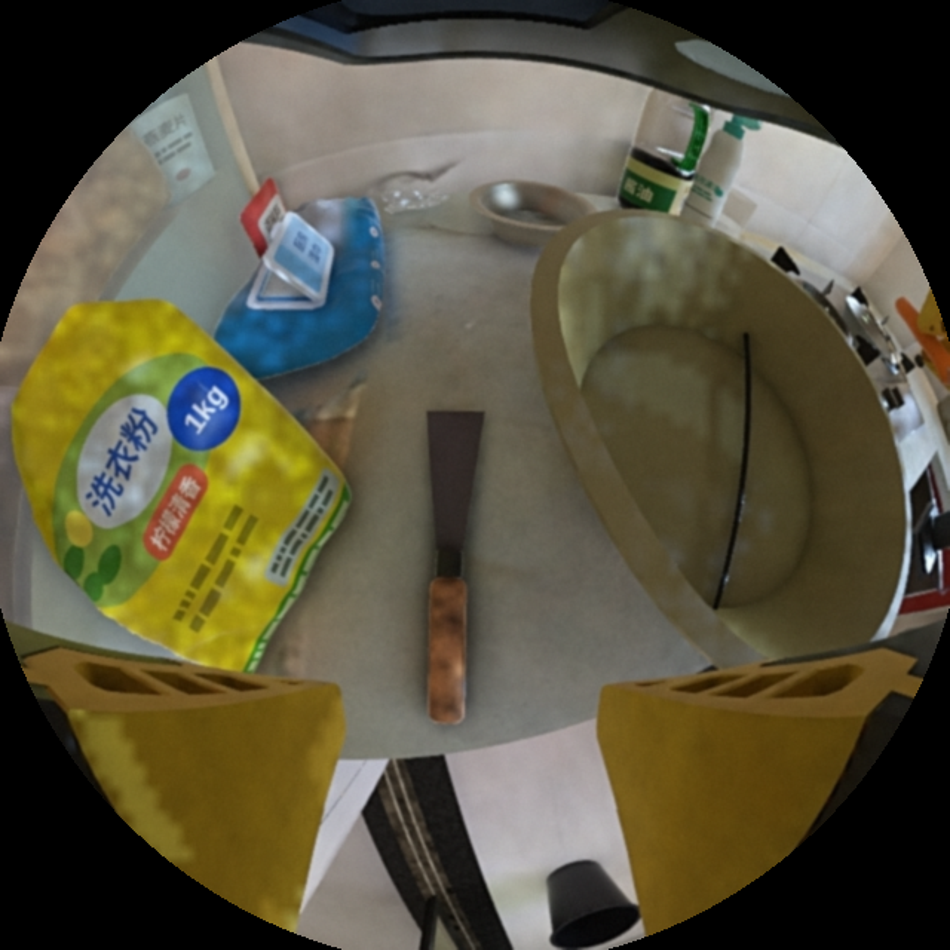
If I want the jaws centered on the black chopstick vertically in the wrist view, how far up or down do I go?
Just 25 millimetres up.
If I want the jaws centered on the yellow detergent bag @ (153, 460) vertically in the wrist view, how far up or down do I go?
Just 61 millimetres up.
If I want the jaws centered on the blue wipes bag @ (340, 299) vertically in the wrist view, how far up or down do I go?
Just 211 millimetres up.
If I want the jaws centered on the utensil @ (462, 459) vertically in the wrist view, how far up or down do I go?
Just 76 millimetres up.
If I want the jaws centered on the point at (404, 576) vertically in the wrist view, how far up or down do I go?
Just 4 millimetres up.
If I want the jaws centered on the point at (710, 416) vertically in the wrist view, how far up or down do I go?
Just 116 millimetres up.
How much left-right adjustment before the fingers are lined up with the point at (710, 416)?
It's 195 millimetres right.
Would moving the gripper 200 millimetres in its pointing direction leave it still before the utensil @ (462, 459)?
no
